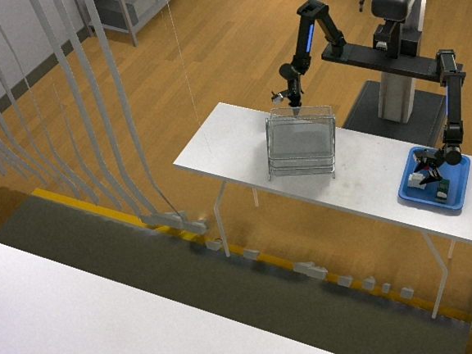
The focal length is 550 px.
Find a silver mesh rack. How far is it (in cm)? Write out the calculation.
Pixel: (300, 128)
Opposite edges: (267, 144), (335, 141)
Size in the image = sqrt((335 - 267)^2 + (144 - 141)^2) = 68 px
Physical size ≈ 26.9 cm
Distance from the camera = focal length * physical size / size in the image = 550 * 26.9 / 68 = 217.6 cm
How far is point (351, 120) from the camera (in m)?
3.13
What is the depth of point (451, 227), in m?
2.08
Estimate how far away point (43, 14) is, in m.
2.00
